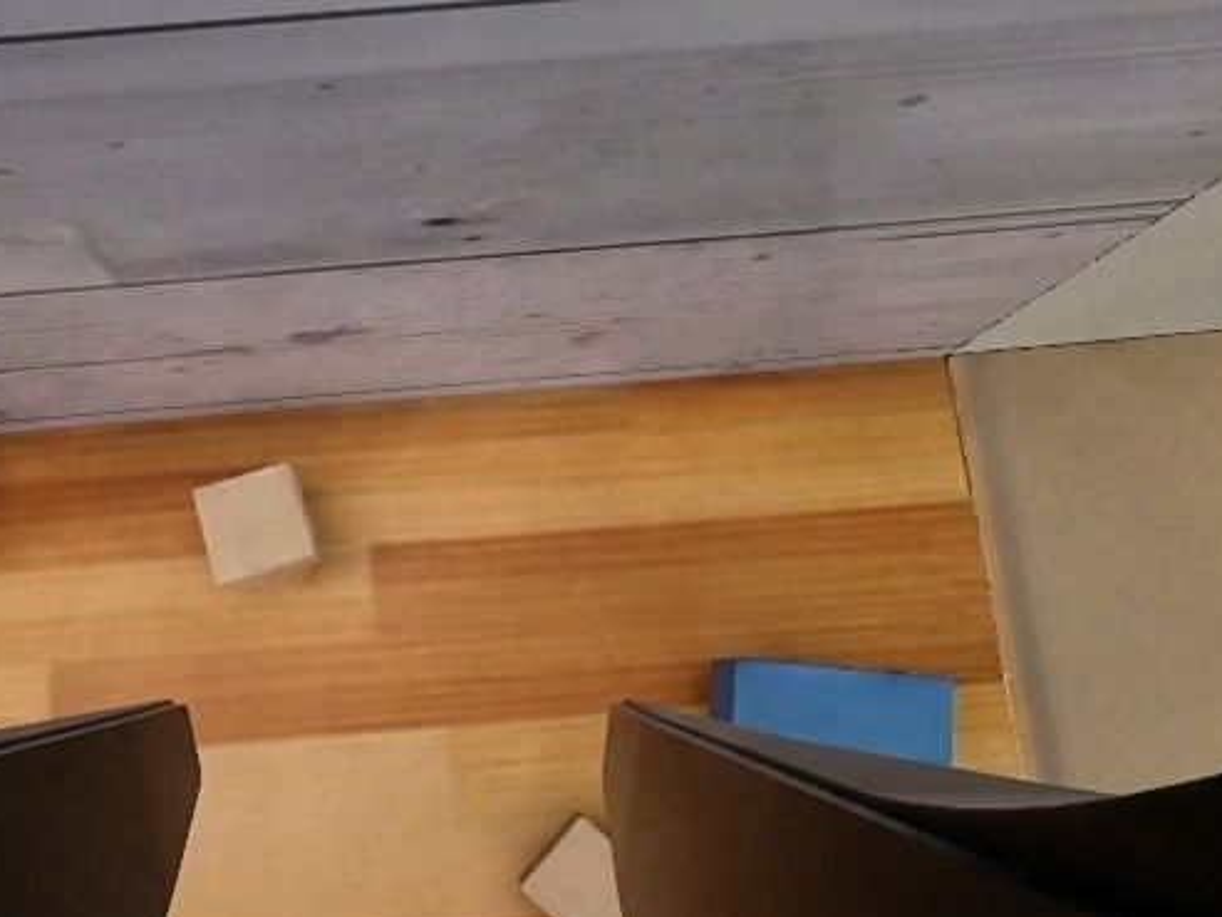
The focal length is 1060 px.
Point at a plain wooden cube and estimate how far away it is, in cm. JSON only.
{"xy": [261, 529], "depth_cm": 29.6}
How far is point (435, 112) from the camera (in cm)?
16.9
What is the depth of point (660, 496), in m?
0.342
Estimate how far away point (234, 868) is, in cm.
32.3
